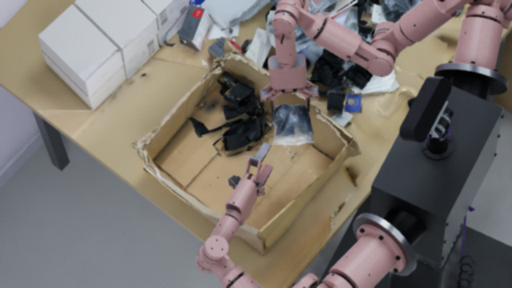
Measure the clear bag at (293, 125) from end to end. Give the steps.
Physical span ~ 9.9 cm
Edge pixels: (293, 105), (293, 144)
Span in pixels = 144 - 105 = 39 px
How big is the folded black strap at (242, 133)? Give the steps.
Physical span ~ 13.7 cm
Edge pixels: (224, 144), (269, 120)
Span in pixels = sqrt((269 - 224)**2 + (144 - 120)**2) = 51 px
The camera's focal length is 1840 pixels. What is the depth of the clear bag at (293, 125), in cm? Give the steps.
Depth = focal length * physical span / span in pixels = 1840 * 9.9 / 39 = 467.1 cm
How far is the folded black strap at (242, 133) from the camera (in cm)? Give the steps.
Depth = focal length * physical span / span in pixels = 1840 * 13.7 / 51 = 494.3 cm
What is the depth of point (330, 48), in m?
4.25
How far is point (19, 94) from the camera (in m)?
4.85
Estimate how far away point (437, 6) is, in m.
4.17
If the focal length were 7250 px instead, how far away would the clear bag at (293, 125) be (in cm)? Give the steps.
Depth = focal length * physical span / span in pixels = 7250 * 9.9 / 39 = 1840.4 cm
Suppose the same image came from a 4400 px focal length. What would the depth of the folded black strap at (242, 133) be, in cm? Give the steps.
Depth = focal length * physical span / span in pixels = 4400 * 13.7 / 51 = 1182.0 cm
